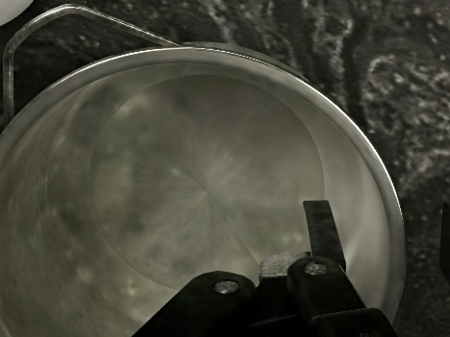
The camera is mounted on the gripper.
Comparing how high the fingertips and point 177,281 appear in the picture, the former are higher.
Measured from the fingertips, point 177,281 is 9 cm away.
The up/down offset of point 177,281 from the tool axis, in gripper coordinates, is 5 cm down.
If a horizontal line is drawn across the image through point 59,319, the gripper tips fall above it.
